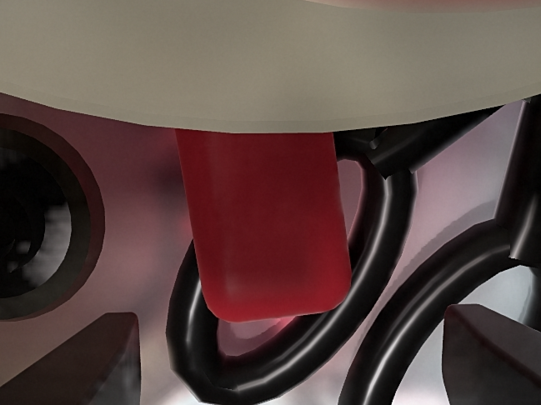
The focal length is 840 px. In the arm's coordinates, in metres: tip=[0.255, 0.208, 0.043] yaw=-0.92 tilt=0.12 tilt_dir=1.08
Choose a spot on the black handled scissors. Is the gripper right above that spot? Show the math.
Black handled scissors: pixel (540, 237)
Where the gripper would land: (284, 272)
Gap right in the picture: about 0.046 m
Gap up in the picture: about 0.001 m
Picture right, in the arm's axes = (cos(yaw), sin(yaw)) = (cos(-0.92), sin(-0.92)) = (0.606, -0.796)
Picture up, in the arm's axes = (-sin(yaw), cos(yaw)) = (0.796, 0.606)
Move = gap right * picture right + gap up * picture up = 0.046 * (0.606, -0.796) + 0.001 * (0.796, 0.606) = (0.029, -0.036) m
Goal = tip + move = (0.255, 0.208) + (0.029, -0.036) = (0.284, 0.172) m
Length of the move = sqrt(0.029^2 + (-0.036)^2) = 0.046 m
Lined up (within 0.02 m)? 0.046 >= 0.02, so no
